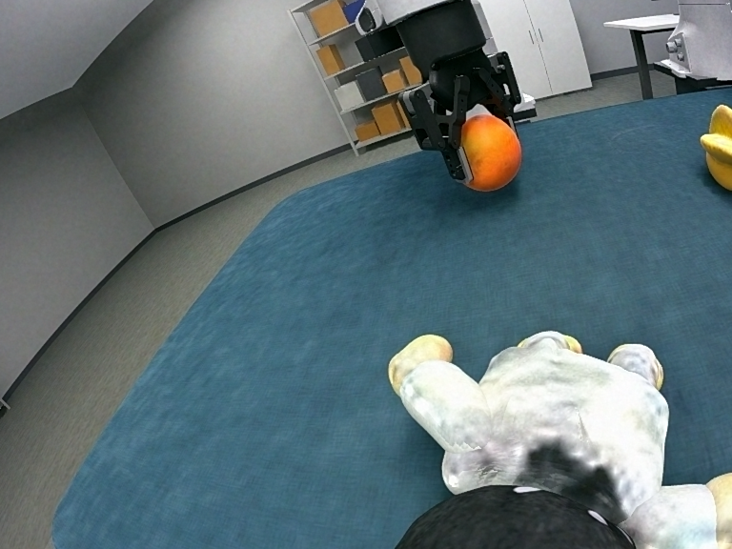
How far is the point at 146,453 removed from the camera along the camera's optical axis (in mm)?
284

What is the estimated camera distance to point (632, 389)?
0.389 ft

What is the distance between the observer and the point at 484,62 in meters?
0.317

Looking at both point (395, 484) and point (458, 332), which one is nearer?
point (395, 484)

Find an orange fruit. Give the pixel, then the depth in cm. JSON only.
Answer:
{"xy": [483, 142], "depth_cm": 32.7}

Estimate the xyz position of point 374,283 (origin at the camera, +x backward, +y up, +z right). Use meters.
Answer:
(-0.361, -0.009, 0.008)

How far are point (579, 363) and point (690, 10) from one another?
2.423ft

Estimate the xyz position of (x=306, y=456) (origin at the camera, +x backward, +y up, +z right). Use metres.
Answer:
(-0.227, -0.119, -0.039)

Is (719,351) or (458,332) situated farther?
(458,332)

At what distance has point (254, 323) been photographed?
0.392m

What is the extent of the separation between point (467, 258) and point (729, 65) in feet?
2.169

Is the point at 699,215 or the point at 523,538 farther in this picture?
the point at 699,215

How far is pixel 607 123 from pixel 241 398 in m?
0.578

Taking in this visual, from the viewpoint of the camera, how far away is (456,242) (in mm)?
359

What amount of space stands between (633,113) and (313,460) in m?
0.606

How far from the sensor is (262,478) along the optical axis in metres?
0.223

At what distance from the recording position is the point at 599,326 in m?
0.211

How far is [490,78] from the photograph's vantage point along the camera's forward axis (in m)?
0.318
